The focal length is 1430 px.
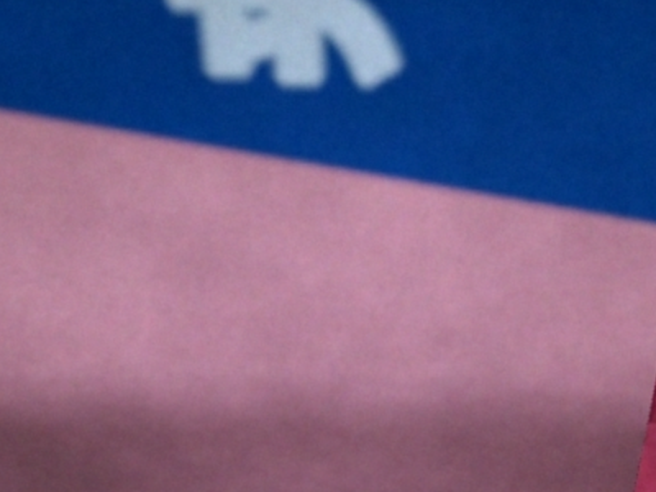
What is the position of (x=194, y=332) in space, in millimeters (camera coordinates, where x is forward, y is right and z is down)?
(105, -10, 6)

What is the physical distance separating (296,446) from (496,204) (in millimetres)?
29

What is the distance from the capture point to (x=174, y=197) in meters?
0.10

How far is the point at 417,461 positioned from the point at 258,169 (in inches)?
1.25

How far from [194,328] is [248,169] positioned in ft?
0.05

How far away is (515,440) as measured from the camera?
0.11 meters

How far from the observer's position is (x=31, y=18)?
0.289 feet

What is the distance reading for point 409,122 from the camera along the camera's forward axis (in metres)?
0.09

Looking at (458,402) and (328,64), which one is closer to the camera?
(328,64)

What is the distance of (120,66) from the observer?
0.296 ft

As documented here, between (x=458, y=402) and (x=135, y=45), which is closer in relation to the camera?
(x=135, y=45)

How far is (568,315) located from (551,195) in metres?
0.01

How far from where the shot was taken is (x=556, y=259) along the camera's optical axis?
0.10 metres

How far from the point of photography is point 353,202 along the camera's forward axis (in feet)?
0.32

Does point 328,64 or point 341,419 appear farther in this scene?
point 341,419

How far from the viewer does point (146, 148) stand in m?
0.09

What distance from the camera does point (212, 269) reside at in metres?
0.10

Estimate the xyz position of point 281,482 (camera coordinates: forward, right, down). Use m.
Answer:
(0.117, -0.004, 0.019)

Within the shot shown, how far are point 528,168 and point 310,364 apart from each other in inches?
0.95

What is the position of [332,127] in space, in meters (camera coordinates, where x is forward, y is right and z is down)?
(0.093, 0.000, -0.008)

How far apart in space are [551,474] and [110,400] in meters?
0.04
